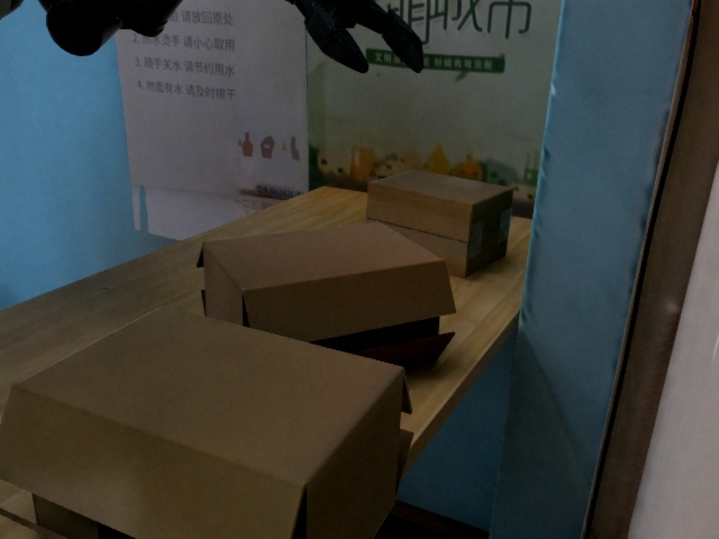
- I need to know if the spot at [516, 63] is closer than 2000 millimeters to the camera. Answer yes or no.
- Yes
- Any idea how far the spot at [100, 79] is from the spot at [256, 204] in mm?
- 414 millimeters
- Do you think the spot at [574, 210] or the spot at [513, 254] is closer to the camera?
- The spot at [574, 210]
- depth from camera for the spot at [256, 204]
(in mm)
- 1253 millimeters
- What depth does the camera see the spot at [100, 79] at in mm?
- 1325 millimeters
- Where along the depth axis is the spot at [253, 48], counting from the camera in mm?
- 1142 millimeters
